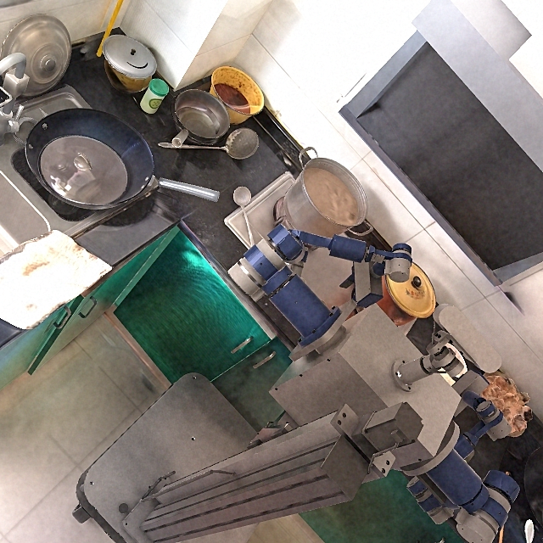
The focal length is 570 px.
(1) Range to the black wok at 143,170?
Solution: 166 cm
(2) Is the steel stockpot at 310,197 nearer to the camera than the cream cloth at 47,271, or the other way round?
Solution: the cream cloth
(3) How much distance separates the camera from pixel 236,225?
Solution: 181 cm
